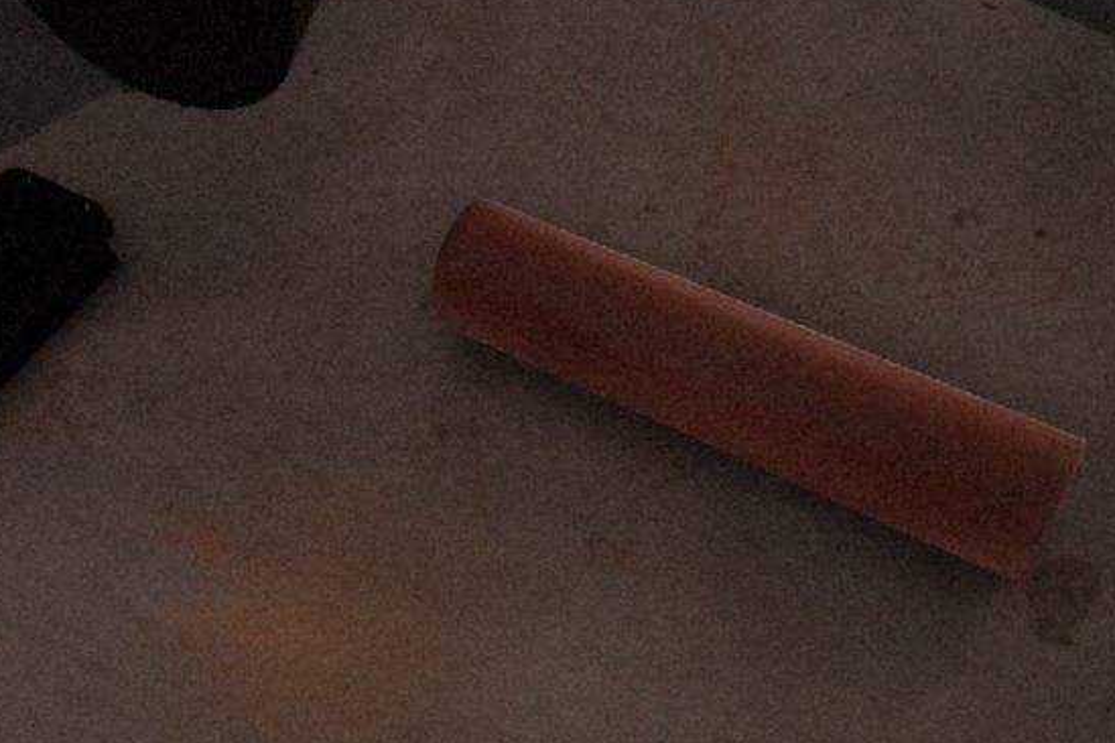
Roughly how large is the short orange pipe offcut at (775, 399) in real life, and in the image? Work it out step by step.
Real size ≈ 25.7 cm
Opposite edges: (436, 262), (1055, 513)
Apparent size = √((1055 − 436)² + (513 − 262)²) = 668 px
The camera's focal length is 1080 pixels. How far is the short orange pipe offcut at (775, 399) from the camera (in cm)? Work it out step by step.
Distance = focal length × real size ÷ apparent size = 1080 × 25.7 ÷ 668 = 41.6 cm
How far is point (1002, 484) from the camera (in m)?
0.38
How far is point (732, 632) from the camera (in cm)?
42.1
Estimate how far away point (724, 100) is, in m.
0.55
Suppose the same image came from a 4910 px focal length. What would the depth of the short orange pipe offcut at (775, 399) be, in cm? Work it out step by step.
Distance = focal length × real size ÷ apparent size = 4910 × 25.7 ÷ 668 = 188.9 cm
